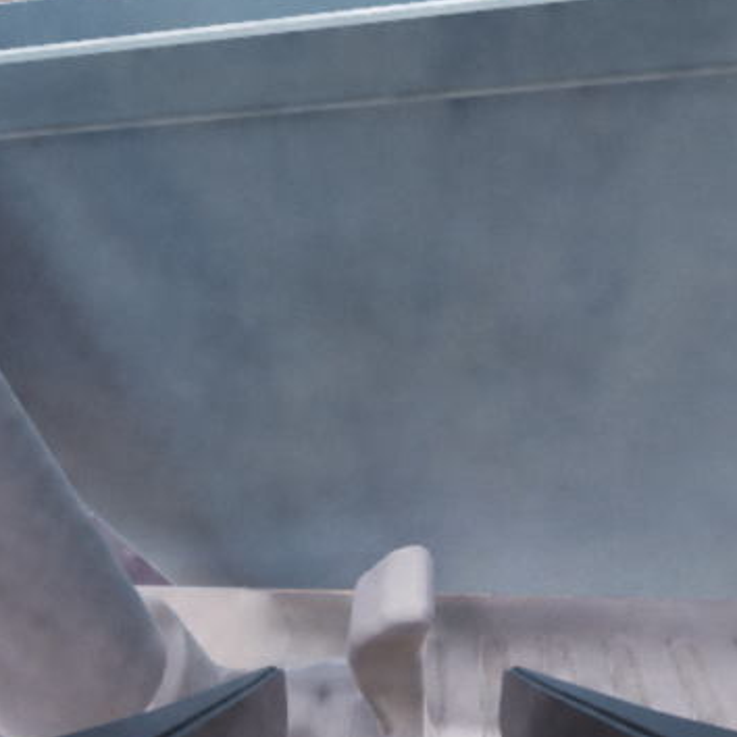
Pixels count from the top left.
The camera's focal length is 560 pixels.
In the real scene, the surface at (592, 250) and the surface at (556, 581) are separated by 85 mm, point to point.
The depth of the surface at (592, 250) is 63 mm.
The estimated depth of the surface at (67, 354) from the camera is 82 mm.
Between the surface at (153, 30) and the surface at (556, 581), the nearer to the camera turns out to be the surface at (153, 30).
